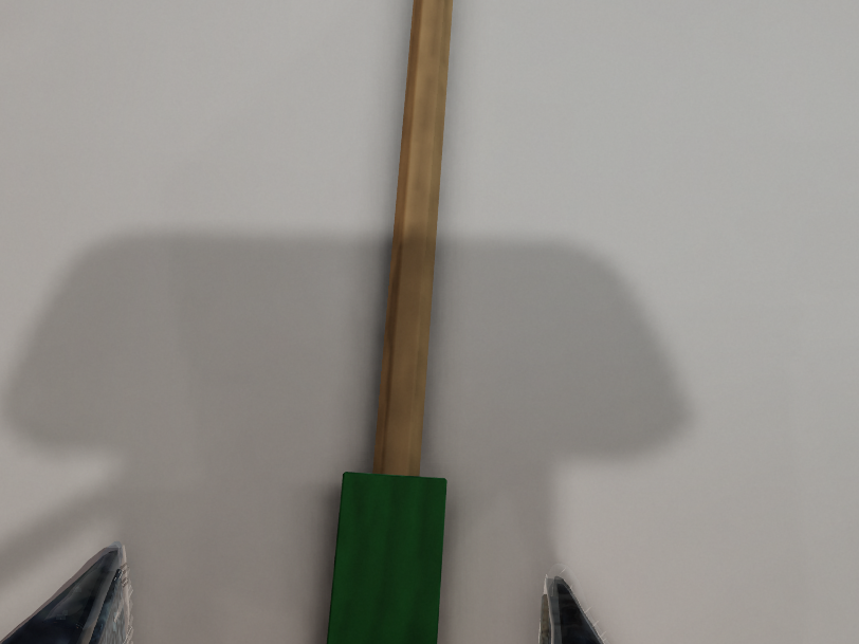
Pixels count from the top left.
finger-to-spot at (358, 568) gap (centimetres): 1.4
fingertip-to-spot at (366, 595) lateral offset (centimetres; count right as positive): +0.2
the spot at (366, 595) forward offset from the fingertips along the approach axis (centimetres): 1.1
